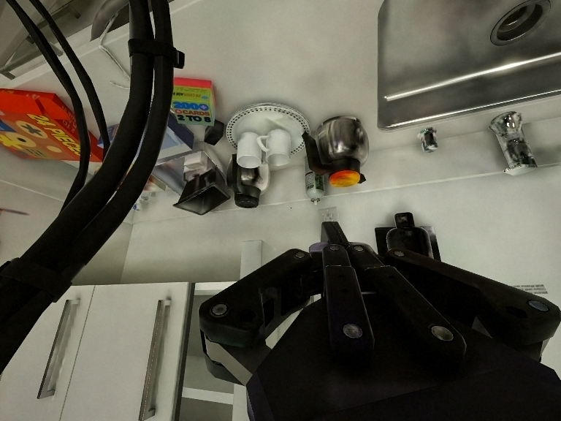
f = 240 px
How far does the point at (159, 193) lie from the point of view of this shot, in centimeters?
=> From where the picture was taken, the point at (159, 193) is about 122.1 centimetres away.
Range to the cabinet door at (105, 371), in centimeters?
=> By my estimate, the cabinet door at (105, 371) is 60.9 centimetres from the camera.
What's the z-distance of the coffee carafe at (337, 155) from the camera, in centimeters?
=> The image puts the coffee carafe at (337, 155) at a depth of 69.6 centimetres.
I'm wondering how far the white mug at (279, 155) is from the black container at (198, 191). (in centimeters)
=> The actual distance between the black container at (198, 191) and the white mug at (279, 155) is close to 31.9 centimetres.
